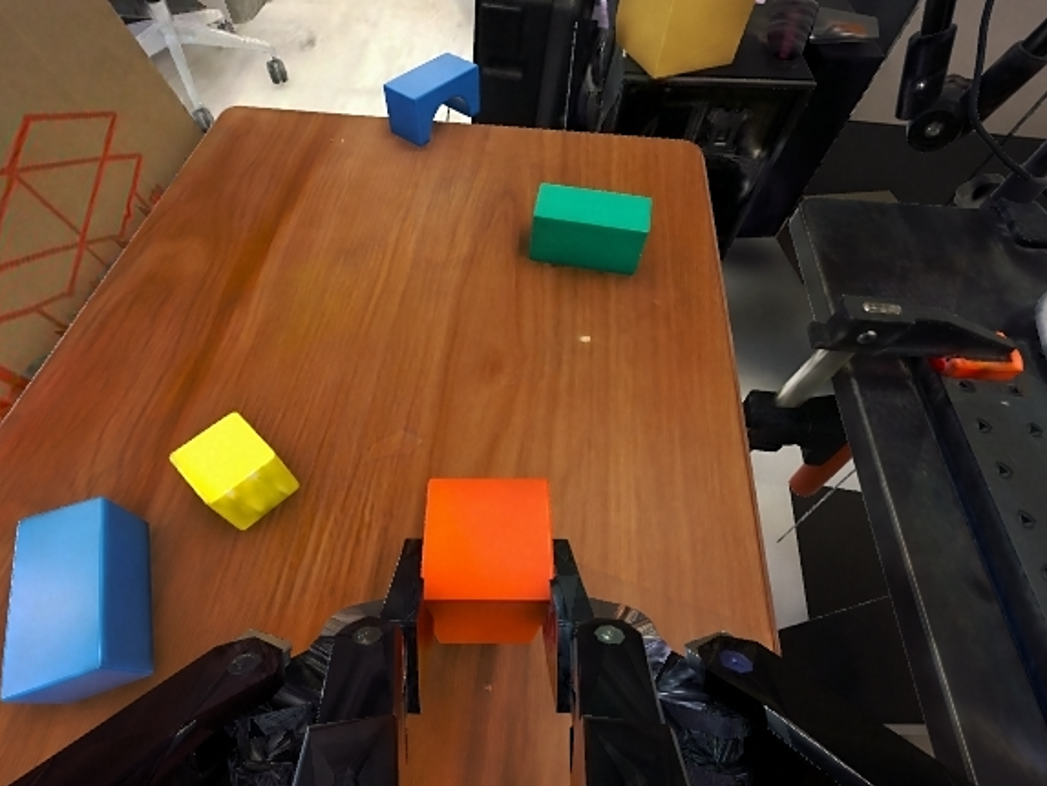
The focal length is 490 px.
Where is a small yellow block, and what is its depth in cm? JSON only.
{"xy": [232, 490], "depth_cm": 17.8}
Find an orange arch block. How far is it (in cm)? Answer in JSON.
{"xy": [496, 596], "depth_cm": 10.5}
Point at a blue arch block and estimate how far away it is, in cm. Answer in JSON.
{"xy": [452, 81], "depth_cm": 31.8}
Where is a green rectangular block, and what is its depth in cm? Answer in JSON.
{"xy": [587, 222], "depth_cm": 25.1}
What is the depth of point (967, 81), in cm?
34.8
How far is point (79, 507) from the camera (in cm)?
17.4
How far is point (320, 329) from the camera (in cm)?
25.3
